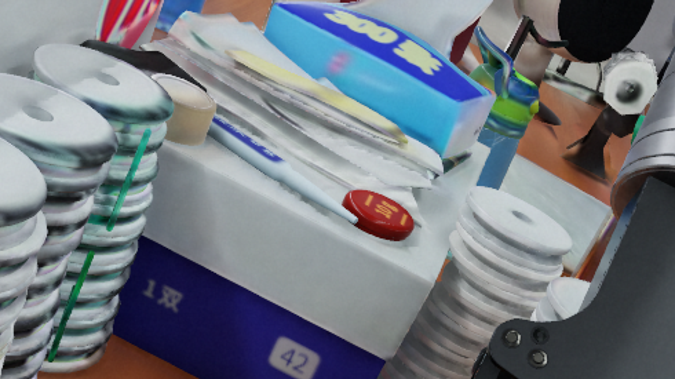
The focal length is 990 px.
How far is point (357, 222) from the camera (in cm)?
53.3
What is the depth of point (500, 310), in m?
0.565
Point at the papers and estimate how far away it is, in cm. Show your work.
Position in the image: (229, 54)
Endpoints: (174, 22), (411, 189)
Size in pixels = sqrt((411 - 174)**2 + (189 - 22)**2) = 290 px
True size ~ 18.1 cm
Depth = focal length * true size / size in pixels = 990 * 18.1 / 290 = 61.8 cm
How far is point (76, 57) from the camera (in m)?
0.479
